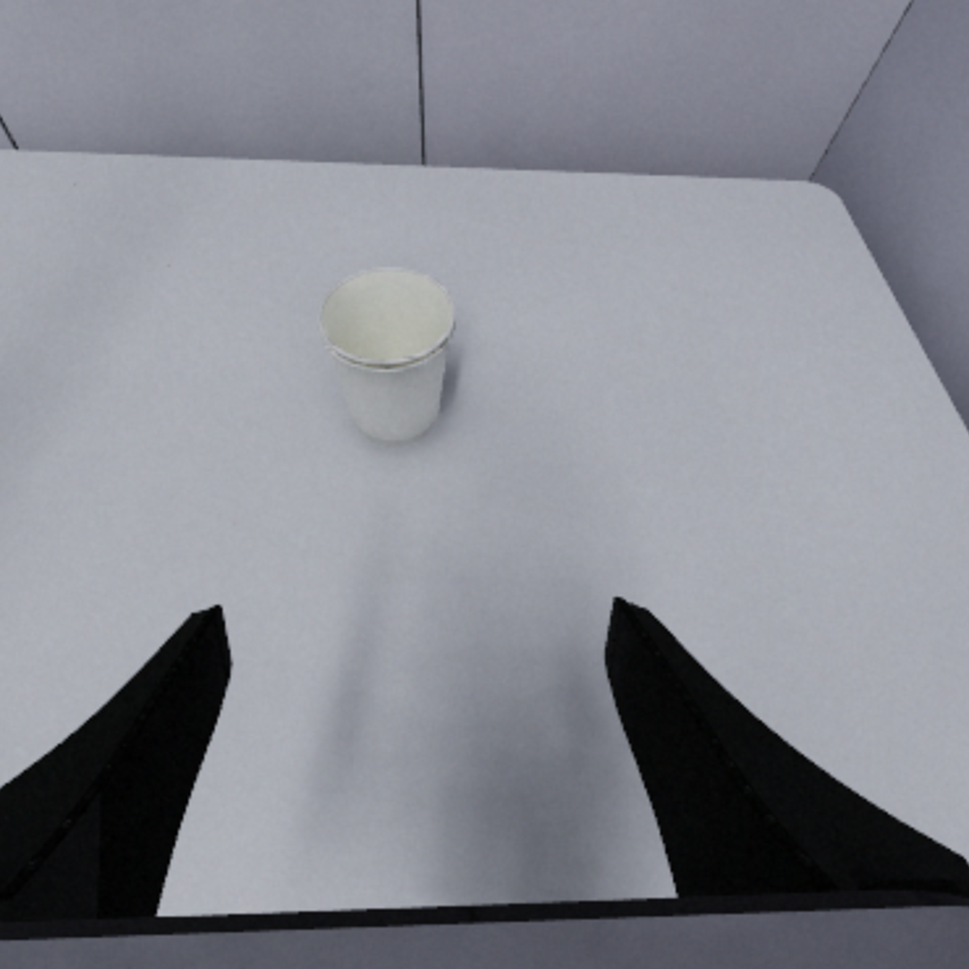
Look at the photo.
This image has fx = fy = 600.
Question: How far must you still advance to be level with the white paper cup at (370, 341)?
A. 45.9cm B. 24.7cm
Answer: B

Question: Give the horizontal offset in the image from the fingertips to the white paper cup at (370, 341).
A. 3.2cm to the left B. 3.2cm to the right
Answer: A

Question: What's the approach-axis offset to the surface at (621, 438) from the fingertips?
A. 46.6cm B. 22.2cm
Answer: B

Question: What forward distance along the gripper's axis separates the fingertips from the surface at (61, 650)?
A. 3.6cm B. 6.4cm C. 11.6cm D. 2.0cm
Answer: C

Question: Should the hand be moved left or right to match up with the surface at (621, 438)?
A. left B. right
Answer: B

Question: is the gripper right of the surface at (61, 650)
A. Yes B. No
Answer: A

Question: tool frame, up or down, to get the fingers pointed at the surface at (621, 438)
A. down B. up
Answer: A

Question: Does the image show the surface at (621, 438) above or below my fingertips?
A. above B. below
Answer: A

